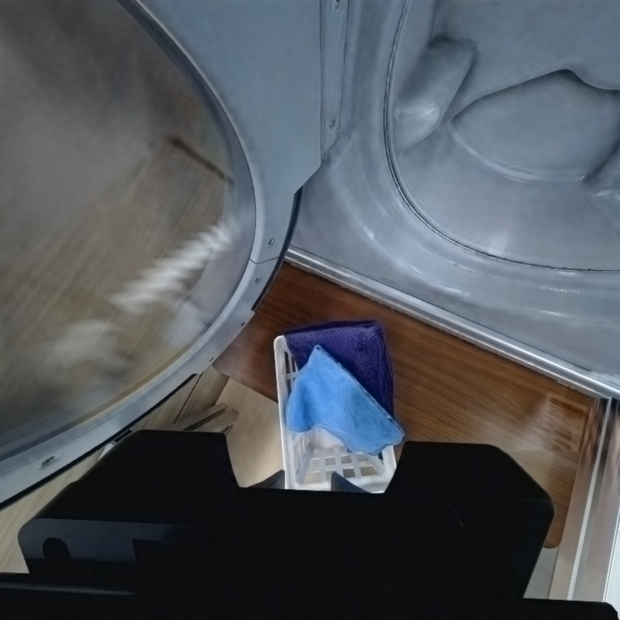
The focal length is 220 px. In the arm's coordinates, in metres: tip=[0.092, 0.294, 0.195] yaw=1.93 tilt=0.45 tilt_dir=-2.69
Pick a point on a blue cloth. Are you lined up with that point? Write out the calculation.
Blue cloth: at (333, 396)
Spot straight below the gripper: (313, 427)
Offset right in the image ≈ 0.018 m
Offset up in the image ≈ 0.036 m
Image right, in the arm's axes = (cos(yaw), sin(yaw)) = (cos(1.93), sin(1.93)) = (-0.352, 0.936)
Image up, in the arm's axes = (-sin(yaw), cos(yaw)) = (-0.936, -0.352)
Move = offset right × image right + offset up × image up = 0.018 × (-0.352, 0.936) + 0.036 × (-0.936, -0.352) = (-0.040, 0.004) m
Goal = tip + move = (0.092, 0.294) + (-0.040, 0.004) = (0.052, 0.298) m
Length of the move = √((-0.040)² + 0.004²) = 0.040 m
Lined up (within 0.02 m)? 0.040 ≥ 0.02, so no
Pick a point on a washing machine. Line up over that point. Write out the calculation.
Washing machine: at (528, 304)
Spot straight below the gripper: (313, 427)
Offset right in the image ≈ 0.180 m
Offset up in the image ≈ 0.121 m
Image right, in the arm's axes = (cos(yaw), sin(yaw)) = (cos(1.93), sin(1.93)) = (-0.352, 0.936)
Image up, in the arm's axes = (-sin(yaw), cos(yaw)) = (-0.936, -0.352)
Move = offset right × image right + offset up × image up = 0.180 × (-0.352, 0.936) + 0.121 × (-0.936, -0.352) = (-0.177, 0.126) m
Goal = tip + move = (0.092, 0.294) + (-0.177, 0.126) = (-0.085, 0.420) m
Length of the move = √((-0.177)² + 0.126²) = 0.217 m
Lined up before moving (within 0.02 m)? 0.217 ≥ 0.02, so no
